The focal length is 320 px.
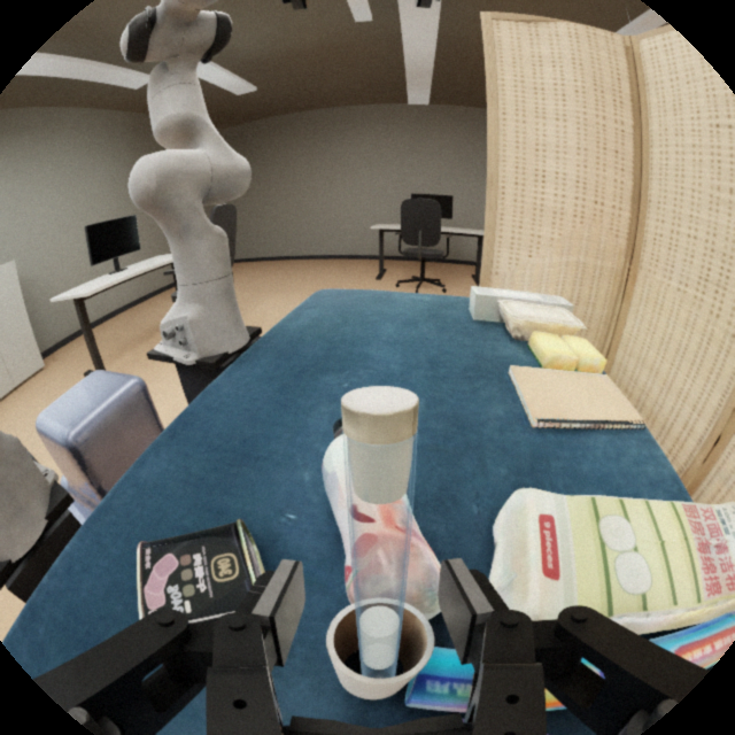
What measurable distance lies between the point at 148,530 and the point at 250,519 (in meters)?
0.11

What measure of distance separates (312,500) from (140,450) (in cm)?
39.3

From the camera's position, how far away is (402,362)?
0.53 metres

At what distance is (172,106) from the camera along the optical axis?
33.7cm

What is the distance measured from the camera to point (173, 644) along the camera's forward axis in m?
0.04

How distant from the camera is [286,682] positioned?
13.3 cm

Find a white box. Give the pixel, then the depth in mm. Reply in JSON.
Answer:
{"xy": [486, 299], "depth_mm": 687}

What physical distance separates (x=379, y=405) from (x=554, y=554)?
181mm

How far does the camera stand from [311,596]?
198mm

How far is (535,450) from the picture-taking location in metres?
0.33

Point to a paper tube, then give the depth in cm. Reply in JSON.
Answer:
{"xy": [422, 643], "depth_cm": 11.0}

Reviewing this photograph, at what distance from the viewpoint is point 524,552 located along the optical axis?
16.3 cm

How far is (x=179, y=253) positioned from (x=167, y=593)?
0.50 meters

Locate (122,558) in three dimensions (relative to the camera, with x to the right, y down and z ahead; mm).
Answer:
(-232, 181, 195)

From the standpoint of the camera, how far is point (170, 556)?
0.559ft

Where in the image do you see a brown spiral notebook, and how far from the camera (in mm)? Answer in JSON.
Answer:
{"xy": [551, 410], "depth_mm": 387}

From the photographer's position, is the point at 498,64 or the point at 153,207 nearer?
the point at 153,207

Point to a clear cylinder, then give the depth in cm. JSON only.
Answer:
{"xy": [377, 531], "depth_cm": 8.3}

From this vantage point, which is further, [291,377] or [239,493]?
[291,377]

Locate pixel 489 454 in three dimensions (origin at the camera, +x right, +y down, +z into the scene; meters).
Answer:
(0.141, 0.100, 0.336)

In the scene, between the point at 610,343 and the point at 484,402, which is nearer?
the point at 484,402
